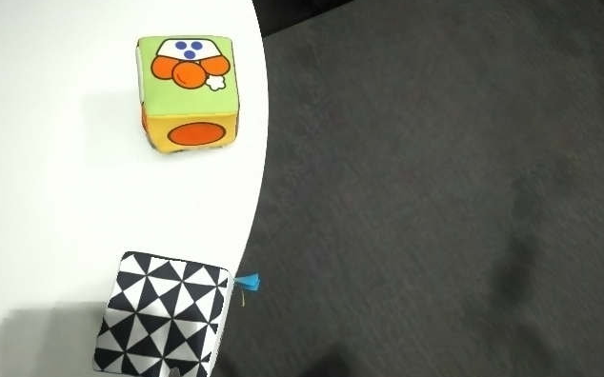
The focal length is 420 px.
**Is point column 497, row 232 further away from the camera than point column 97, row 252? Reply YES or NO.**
YES

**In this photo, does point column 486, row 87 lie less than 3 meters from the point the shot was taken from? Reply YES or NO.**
YES

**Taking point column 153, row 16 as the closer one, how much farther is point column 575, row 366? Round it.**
0.8 meters

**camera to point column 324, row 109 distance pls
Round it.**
1.3 meters

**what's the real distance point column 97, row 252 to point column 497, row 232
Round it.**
1.2 meters

